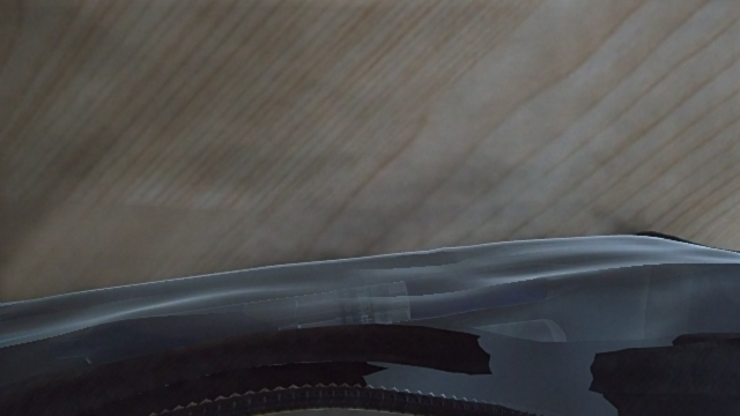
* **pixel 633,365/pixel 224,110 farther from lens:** pixel 224,110
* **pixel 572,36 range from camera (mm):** 122
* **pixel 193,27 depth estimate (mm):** 113
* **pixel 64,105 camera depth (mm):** 115
